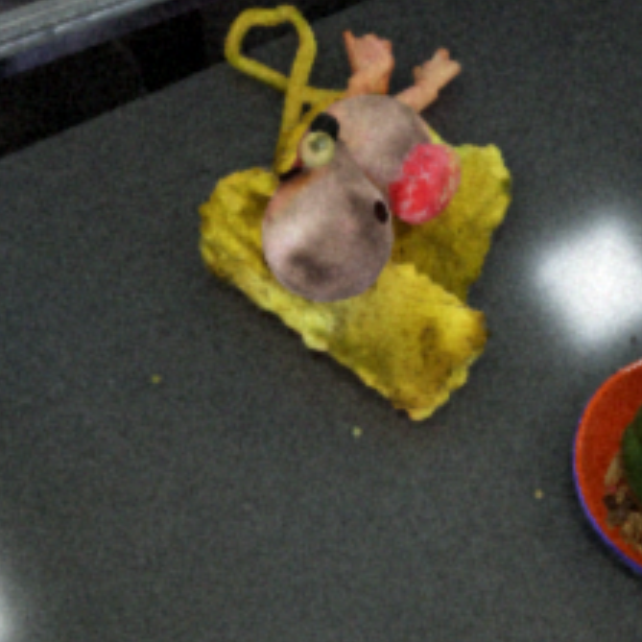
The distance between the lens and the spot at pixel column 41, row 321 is ninety-two centimetres.
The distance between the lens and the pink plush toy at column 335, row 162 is eighty-two centimetres.
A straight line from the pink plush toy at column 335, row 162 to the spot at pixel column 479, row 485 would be twenty-one centimetres long.
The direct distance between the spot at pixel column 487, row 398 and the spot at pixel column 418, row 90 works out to twenty-one centimetres.
